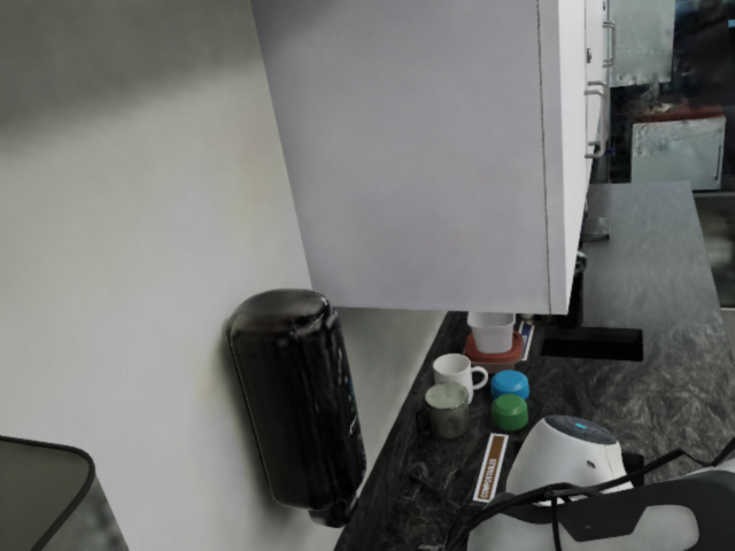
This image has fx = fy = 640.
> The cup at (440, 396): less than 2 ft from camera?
No
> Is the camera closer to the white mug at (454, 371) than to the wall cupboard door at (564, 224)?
No
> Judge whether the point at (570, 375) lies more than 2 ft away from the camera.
Yes
